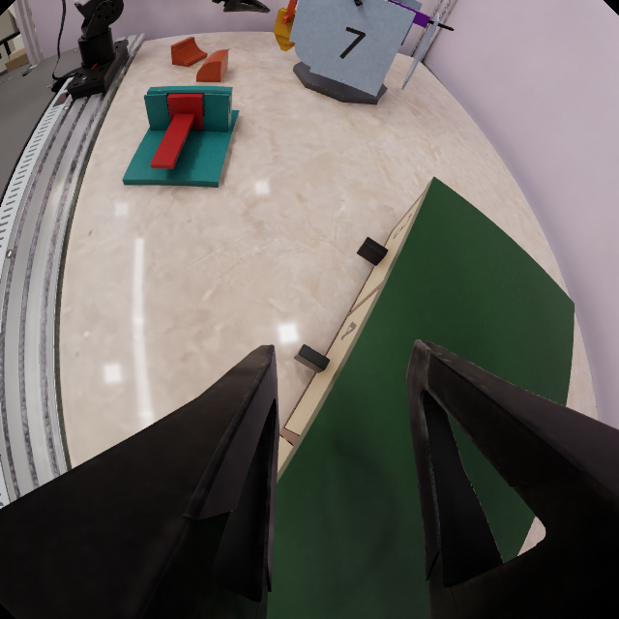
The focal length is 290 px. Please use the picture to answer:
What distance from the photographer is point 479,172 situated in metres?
0.404

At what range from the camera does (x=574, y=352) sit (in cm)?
33.2

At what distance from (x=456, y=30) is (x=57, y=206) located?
3.020 ft

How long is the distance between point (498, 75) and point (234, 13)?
2.032 ft

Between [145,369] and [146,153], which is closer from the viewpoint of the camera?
[145,369]

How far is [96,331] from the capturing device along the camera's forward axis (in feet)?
0.684

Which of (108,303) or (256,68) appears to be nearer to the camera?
(108,303)

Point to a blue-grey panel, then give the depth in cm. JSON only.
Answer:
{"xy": [359, 58], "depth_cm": 28.6}

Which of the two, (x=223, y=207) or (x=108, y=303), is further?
(x=223, y=207)

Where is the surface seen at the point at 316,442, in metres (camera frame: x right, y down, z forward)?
(0.004, 0.066, 0.136)

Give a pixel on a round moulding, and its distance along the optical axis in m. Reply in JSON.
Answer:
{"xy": [210, 70], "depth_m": 0.323}

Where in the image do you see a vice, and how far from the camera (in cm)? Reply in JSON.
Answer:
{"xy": [174, 115], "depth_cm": 26.0}

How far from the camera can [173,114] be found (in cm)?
25.8

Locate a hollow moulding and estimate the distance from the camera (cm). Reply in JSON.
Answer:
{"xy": [185, 58], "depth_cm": 34.4}

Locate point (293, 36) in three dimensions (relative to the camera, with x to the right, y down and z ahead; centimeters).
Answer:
(-2.2, -36.9, 27.5)

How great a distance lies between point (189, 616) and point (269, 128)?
1.338 feet

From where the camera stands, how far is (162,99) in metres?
0.238

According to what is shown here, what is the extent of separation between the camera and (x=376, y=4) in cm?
20.7

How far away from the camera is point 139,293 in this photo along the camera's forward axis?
8.98 inches

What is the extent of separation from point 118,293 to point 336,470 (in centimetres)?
22.6

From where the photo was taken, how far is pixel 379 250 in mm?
245
